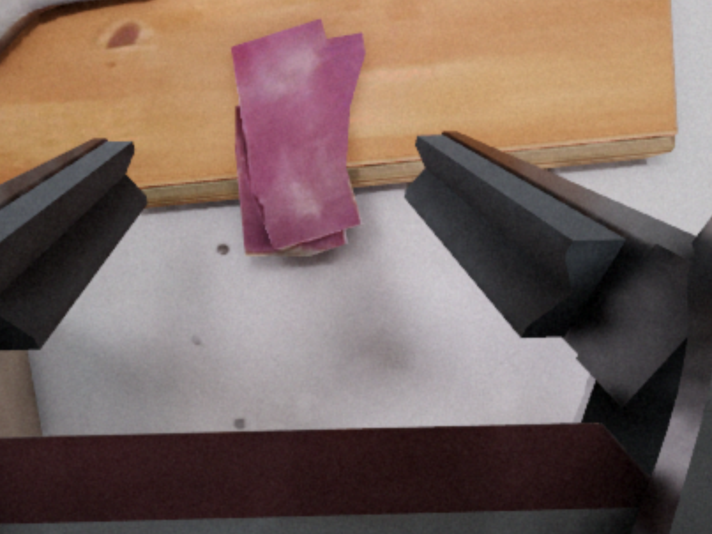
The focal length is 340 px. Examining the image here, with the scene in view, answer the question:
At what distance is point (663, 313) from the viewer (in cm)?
5.5

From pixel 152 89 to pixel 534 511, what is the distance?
189 mm

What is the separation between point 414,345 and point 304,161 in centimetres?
11.9

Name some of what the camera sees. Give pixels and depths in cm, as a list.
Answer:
- purple sandpaper sheets (304, 128): 15.8 cm

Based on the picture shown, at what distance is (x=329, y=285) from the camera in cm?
19.3

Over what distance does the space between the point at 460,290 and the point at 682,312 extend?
0.161m

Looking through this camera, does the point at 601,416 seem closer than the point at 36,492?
No

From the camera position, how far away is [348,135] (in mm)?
167

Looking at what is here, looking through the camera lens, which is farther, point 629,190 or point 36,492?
point 629,190

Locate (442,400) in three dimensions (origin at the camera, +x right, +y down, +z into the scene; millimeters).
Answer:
(41, 75, 214)

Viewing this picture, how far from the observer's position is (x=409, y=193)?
0.111 m

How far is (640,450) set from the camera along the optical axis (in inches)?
2.18

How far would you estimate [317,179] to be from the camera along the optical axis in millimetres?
160

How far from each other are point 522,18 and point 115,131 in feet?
0.665

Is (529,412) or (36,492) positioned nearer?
(36,492)

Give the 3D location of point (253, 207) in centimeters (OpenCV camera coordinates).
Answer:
(-5.4, -2.9, 15.5)

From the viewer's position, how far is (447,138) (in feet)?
0.337

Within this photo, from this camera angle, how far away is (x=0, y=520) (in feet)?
0.049
